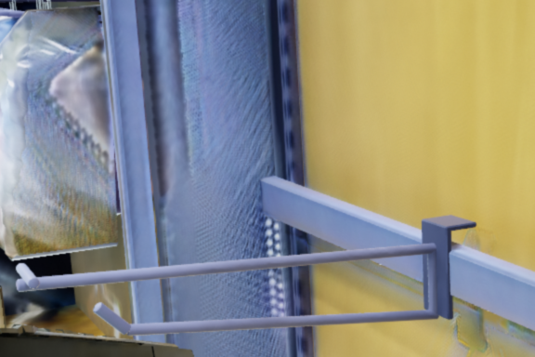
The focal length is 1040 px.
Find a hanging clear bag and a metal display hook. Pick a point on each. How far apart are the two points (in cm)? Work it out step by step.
Hanging clear bag: at (57, 99), depth ≈ 84.3 cm
Metal display hook: at (431, 231), depth ≈ 60.0 cm
Gap across the image ≈ 31.0 cm
Depth gap = 84.3 - 60.0 = 24.3 cm
Total distance = sqrt(gap across the image^2 + depth gap^2) = sqrt(31.0^2 + 24.3^2) = 39.4 cm
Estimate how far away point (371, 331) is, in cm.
77.7
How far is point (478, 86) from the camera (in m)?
0.603
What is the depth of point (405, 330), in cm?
72.9
